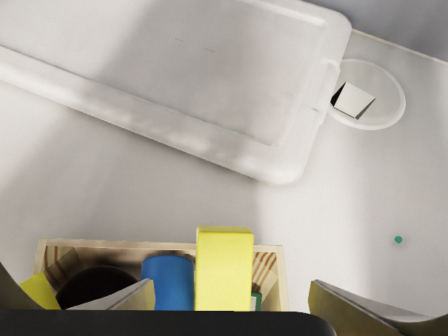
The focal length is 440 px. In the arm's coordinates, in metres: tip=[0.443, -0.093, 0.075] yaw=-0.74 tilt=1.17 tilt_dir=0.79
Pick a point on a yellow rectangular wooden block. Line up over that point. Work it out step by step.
Yellow rectangular wooden block: at (215, 249)
Going straight down, the gripper lands at: (212, 333)
Gap right in the picture ≈ -0.001 m
Gap up in the picture ≈ 0.035 m
Picture right, in the arm's axes = (cos(yaw), sin(yaw)) = (cos(-0.74), sin(-0.74)) = (0.738, -0.674)
Picture up, in the arm's axes = (-sin(yaw), cos(yaw)) = (0.674, 0.738)
Move = gap right * picture right + gap up * picture up = -0.001 * (0.738, -0.674) + 0.035 * (0.674, 0.738) = (0.023, 0.027) m
New position = tip + move = (0.443, -0.093) + (0.023, 0.027) = (0.466, -0.066) m
Distance to move = sqrt(0.023^2 + 0.027^2) = 0.035 m
Lined up before moving (within 0.02 m)? 0.035 >= 0.02, so no
